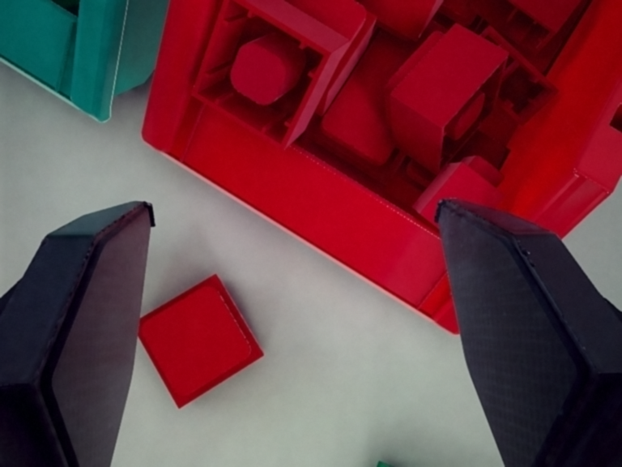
(1) Give me the fingertip distance to the red block @ (215, 343). Tell me briefly.
Solution: Something like 7.7 centimetres.
(2) State whether the surface at (352, 137) appears left or right of the gripper. Tell me briefly.
Solution: Confirmed: right.
(3) Does the end effector need a leftward or rightward shift to align with the surface at (501, 10)? Tell me briefly.
Solution: Right, no doubt.
(4) How far does the arm still need to advance before the fingertips are even with the surface at (288, 177)? Tell me briefly.
Solution: Roughly 5.5 centimetres.
(5) Is the surface at (501, 10) still farther away than 7 centimetres along the line the tool tip is pointing?
Solution: yes
